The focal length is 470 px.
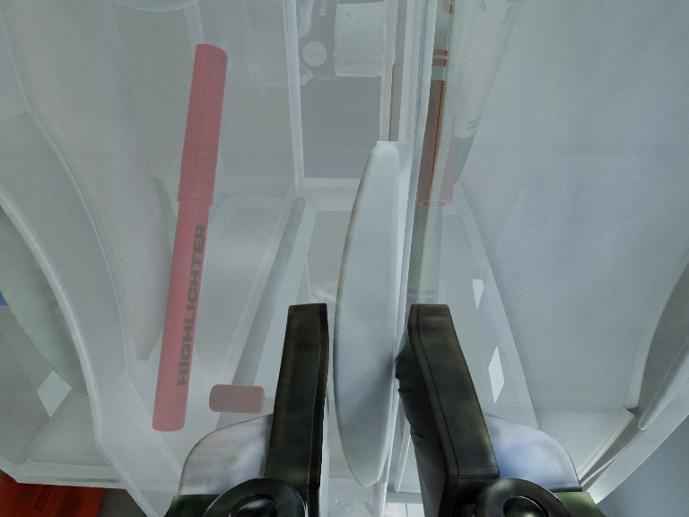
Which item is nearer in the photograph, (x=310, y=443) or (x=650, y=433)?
(x=310, y=443)

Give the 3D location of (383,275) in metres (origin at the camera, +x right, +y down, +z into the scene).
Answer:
(0.006, 0.003, 0.075)

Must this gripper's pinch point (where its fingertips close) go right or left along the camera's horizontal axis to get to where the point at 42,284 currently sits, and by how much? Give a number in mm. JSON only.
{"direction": "left", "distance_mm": 74}

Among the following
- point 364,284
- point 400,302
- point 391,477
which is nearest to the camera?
point 364,284

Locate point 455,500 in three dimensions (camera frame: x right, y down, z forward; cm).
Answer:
(1.5, 3.2, 6.1)

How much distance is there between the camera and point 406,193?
3.15 inches

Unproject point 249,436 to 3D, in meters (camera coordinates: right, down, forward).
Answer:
(-0.014, 0.026, 0.067)

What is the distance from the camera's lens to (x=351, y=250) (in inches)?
2.82

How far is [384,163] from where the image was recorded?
0.221 ft

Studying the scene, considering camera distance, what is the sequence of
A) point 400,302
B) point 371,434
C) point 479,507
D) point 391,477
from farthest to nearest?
point 391,477 > point 400,302 > point 371,434 > point 479,507

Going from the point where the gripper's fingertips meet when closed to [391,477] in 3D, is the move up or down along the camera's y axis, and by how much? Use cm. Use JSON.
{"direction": "down", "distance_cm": 7.6}

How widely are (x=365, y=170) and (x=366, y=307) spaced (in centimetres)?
2.3

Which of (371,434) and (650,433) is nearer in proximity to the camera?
(371,434)

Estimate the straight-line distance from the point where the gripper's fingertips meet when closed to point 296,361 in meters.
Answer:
0.02

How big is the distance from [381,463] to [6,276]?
0.313 ft

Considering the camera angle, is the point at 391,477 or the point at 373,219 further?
the point at 391,477

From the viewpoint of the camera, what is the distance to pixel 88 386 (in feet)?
0.39

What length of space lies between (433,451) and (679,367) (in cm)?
8.0

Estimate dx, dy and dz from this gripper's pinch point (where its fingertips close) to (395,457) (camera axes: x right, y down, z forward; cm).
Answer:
(1.9, 7.0, 10.8)

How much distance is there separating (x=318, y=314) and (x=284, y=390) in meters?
0.02

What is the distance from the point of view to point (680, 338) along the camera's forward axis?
4.67 inches

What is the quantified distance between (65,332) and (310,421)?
0.08m

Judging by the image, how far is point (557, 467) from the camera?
0.06 meters

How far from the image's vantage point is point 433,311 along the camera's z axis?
87 millimetres

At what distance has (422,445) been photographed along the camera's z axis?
0.234 ft

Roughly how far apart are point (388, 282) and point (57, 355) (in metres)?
0.10

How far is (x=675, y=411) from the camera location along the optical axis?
136 mm
